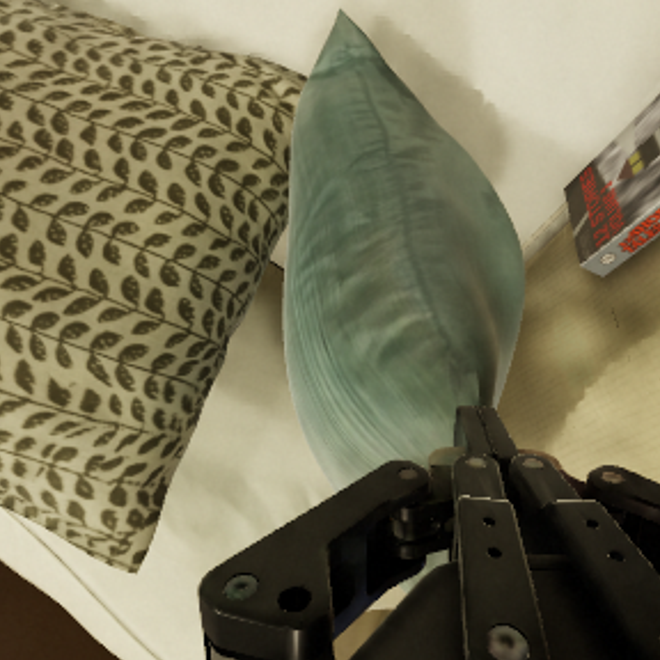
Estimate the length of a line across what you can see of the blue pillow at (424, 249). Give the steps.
Real size: about 16.5 cm
Edge pixels: (287, 249), (522, 249)
Apparent size = 522 - 287 = 235 px
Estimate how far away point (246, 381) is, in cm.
55.1
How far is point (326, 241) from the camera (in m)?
0.28
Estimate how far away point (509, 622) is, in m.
0.07
